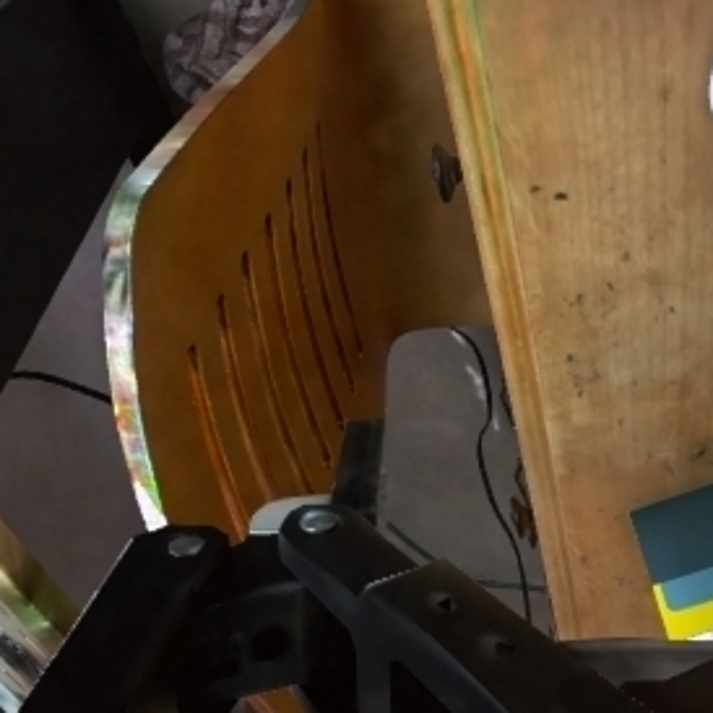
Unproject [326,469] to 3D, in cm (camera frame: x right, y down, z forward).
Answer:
(-2.0, 7.9, 60.8)

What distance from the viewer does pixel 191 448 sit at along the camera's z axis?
16.41 inches

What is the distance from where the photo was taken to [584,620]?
53.0 cm

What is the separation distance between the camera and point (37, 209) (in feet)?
2.34

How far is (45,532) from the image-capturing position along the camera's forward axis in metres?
1.55

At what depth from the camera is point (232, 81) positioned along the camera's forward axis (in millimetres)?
397

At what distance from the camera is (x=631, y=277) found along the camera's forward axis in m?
0.39

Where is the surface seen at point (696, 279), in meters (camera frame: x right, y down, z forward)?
(0.152, -0.034, 0.385)

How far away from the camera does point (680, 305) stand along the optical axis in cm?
39.3

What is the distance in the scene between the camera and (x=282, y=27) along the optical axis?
1.551 feet

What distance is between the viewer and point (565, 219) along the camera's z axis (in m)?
0.37

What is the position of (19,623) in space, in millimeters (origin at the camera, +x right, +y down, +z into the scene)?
(-200, 159, 529)
